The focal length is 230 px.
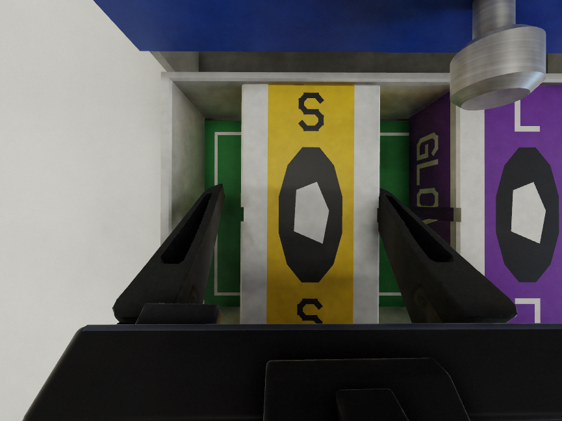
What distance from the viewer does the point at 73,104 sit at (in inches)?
6.81

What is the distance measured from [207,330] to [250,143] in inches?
3.36

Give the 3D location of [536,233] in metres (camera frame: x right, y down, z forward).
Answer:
(0.125, 0.011, 0.114)

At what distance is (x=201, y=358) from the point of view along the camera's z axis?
45 mm

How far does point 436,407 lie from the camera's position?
3.4 centimetres

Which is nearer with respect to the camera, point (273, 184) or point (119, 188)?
point (273, 184)

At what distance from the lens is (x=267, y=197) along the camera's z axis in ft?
0.37

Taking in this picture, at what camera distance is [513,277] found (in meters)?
0.12

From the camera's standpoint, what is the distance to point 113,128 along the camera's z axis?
0.17m

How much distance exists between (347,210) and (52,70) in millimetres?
238

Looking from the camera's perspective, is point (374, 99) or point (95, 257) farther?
point (95, 257)

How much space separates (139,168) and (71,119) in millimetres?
63

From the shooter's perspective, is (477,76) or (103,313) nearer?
(477,76)

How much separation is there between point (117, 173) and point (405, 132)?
210 mm

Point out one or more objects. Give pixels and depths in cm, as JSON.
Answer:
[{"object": "yellow box", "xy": [298, 177], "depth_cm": 11.3}]

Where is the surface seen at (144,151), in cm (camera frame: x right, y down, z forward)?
(-10.3, -4.5, 17.5)

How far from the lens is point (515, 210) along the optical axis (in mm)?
114

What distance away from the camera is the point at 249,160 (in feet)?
0.37
